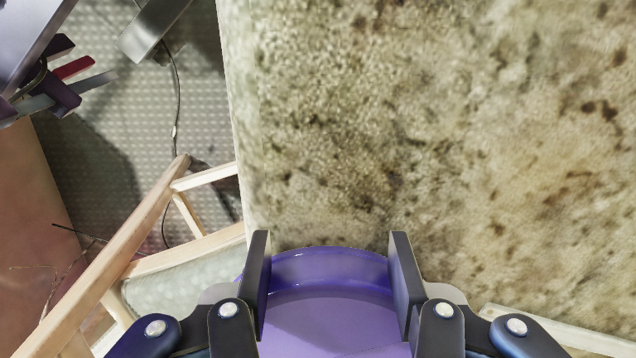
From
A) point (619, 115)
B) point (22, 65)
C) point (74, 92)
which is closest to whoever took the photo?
point (619, 115)

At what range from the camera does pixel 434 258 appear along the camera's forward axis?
0.162 metres

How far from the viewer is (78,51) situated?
1046 millimetres

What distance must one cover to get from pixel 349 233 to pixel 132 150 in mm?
1212

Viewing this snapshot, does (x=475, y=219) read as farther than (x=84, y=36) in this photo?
No

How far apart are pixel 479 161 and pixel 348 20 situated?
73 millimetres

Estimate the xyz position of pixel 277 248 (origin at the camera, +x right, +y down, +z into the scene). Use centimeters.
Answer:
(-1.8, 3.1, 16.0)

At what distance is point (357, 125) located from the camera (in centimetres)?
13.4

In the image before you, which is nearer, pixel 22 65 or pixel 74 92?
pixel 22 65

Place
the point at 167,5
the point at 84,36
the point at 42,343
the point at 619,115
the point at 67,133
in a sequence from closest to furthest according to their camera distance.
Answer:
the point at 619,115 < the point at 42,343 < the point at 167,5 < the point at 84,36 < the point at 67,133

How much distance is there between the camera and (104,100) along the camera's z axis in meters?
1.111

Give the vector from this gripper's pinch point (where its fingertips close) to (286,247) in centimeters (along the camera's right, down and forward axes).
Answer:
(-2.0, 0.2, 0.9)

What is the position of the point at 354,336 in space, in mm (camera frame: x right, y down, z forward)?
(16, 67, 153)

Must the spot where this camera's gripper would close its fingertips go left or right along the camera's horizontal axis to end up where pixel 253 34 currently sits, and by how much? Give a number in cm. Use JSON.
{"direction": "left", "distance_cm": 2.7}

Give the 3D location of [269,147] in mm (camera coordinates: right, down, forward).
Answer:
(-19, -12, 138)

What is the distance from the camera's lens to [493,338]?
0.323ft

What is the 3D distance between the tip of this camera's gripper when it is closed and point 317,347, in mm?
46

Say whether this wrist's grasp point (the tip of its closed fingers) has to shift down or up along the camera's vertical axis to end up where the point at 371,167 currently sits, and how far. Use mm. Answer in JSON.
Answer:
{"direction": "up", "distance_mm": 32}

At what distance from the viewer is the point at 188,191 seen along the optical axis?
4.118ft

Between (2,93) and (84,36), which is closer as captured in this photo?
(2,93)

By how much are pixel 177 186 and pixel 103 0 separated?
0.551 m

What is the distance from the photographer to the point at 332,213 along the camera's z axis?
5.97 inches

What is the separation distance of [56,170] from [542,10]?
1464mm

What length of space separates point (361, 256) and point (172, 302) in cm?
58.0

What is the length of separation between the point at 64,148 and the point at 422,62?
4.514ft

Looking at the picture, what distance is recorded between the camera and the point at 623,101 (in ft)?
0.425

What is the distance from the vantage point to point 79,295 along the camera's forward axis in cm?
59.9
